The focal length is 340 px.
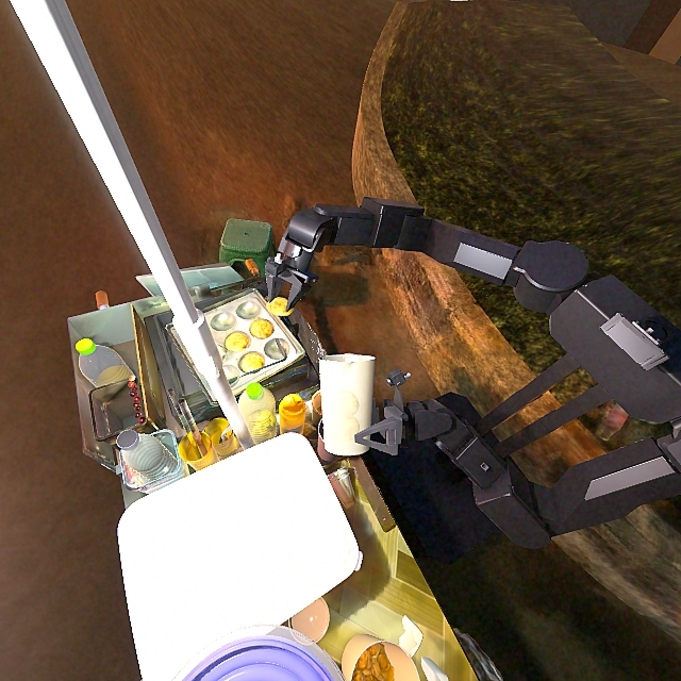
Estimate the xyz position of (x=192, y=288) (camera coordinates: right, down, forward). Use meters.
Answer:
(-0.397, -0.138, 0.905)

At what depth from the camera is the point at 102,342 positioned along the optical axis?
3.032 feet

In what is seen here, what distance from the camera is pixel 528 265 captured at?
2.314 ft

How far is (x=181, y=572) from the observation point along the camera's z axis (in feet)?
1.90

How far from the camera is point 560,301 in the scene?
0.69 metres

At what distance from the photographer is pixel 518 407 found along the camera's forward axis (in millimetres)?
1028

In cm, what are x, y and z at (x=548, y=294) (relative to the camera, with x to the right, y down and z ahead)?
(42.5, -9.5, 69.2)

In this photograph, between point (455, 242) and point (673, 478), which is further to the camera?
point (455, 242)

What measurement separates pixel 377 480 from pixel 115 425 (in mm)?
1161

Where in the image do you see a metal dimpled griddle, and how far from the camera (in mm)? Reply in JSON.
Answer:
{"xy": [239, 309], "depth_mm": 906}

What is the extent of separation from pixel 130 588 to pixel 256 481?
9.81 inches

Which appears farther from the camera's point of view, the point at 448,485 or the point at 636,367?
the point at 448,485

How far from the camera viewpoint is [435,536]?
54.33 inches

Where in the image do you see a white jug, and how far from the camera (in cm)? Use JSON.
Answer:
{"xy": [346, 380], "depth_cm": 59.6}

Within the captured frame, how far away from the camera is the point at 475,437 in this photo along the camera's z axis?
0.69 meters

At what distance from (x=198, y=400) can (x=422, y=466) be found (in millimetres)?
1120

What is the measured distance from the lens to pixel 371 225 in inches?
31.11

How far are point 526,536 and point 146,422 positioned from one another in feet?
2.69

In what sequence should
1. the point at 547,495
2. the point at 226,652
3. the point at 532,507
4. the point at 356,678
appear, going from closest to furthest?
the point at 226,652 → the point at 356,678 → the point at 532,507 → the point at 547,495
